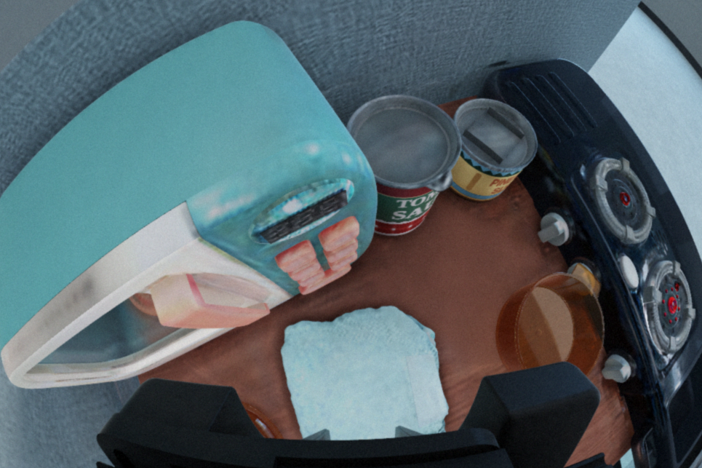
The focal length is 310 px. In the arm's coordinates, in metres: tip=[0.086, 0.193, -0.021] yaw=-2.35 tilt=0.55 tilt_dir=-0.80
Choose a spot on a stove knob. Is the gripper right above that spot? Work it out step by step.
Stove knob: pixel (616, 368)
Where the gripper would land: (360, 405)
Offset right in the picture ≈ 0.221 m
Offset up in the picture ≈ -0.005 m, after correcting for the viewing angle (in raw pixels, the point is above the landing spot)
Picture right, in the arm's axes = (cos(yaw), sin(yaw)) = (cos(-2.35), sin(-2.35)) = (-0.703, -0.711)
Picture up, in the arm's axes = (-sin(yaw), cos(yaw)) = (0.711, -0.703)
Move = offset right · picture right + offset up · picture up = 0.221 · (-0.703, -0.711) + (-0.005) · (0.711, -0.703) = (-0.159, -0.154) m
Goal = tip + move = (0.086, 0.193) + (-0.159, -0.154) = (-0.073, 0.039) m
Distance to move = √((-0.159)² + (-0.154)²) = 0.221 m
Lined up (within 0.02 m)? 0.221 ≥ 0.02, so no
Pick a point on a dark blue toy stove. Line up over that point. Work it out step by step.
Dark blue toy stove: pixel (565, 176)
Where the gripper would land: (360, 405)
Offset right in the picture ≈ 0.175 m
Offset up in the picture ≈ 0.160 m
Picture right, in the arm's axes = (cos(yaw), sin(yaw)) = (cos(-2.35), sin(-2.35)) = (-0.703, -0.711)
Picture up, in the arm's axes = (-sin(yaw), cos(yaw)) = (0.711, -0.703)
Move = offset right · picture right + offset up · picture up = 0.175 · (-0.703, -0.711) + 0.160 · (0.711, -0.703) = (-0.009, -0.237) m
Goal = tip + move = (0.086, 0.193) + (-0.009, -0.237) = (0.077, -0.044) m
Distance to move = √((-0.009)² + (-0.237)²) = 0.237 m
Lined up to begin with (within 0.02 m)? 0.237 ≥ 0.02, so no
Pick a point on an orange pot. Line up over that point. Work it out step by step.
Orange pot: pixel (556, 329)
Where the gripper would land: (360, 405)
Offset right in the picture ≈ 0.168 m
Offset up in the picture ≈ 0.039 m
Picture right, in the arm's axes = (cos(yaw), sin(yaw)) = (cos(-2.35), sin(-2.35)) = (-0.703, -0.711)
Picture up, in the arm's axes = (-sin(yaw), cos(yaw)) = (0.711, -0.703)
Move = offset right · picture right + offset up · picture up = 0.168 · (-0.703, -0.711) + 0.039 · (0.711, -0.703) = (-0.090, -0.147) m
Goal = tip + move = (0.086, 0.193) + (-0.090, -0.147) = (-0.004, 0.046) m
Distance to move = √((-0.090)² + (-0.147)²) = 0.172 m
Lined up to begin with (within 0.02 m)? 0.172 ≥ 0.02, so no
